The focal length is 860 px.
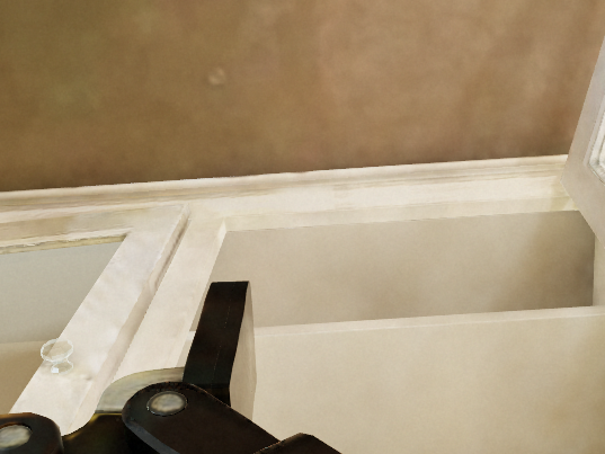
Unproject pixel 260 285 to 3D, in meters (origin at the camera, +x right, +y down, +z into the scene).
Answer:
(-0.057, 0.082, 1.210)

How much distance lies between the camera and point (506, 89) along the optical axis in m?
1.214

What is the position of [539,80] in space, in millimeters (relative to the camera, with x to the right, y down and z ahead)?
(336, -208, 1206)

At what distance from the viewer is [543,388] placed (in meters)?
0.913

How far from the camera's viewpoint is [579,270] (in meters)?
1.174

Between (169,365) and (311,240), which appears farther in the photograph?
(311,240)

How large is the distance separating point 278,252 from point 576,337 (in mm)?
448

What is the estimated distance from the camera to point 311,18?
1196 millimetres

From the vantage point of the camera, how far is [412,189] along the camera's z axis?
121.6cm

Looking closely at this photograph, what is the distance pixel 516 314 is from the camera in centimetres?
89.4

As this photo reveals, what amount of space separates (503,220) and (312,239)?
261mm

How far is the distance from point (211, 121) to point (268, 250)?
0.213m

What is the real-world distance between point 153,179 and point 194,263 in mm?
293

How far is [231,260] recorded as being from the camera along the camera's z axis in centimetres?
119.9

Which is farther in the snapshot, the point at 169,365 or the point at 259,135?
the point at 259,135

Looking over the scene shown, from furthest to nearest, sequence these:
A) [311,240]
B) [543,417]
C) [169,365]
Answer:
[311,240], [543,417], [169,365]

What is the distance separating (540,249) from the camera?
1.166 m

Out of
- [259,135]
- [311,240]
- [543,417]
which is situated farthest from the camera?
[259,135]

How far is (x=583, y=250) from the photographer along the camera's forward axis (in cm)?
116.3

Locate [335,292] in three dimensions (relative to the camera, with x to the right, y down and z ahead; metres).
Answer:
(0.046, 0.092, 1.207)

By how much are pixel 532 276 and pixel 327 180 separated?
32.4cm

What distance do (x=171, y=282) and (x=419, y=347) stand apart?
0.292 m
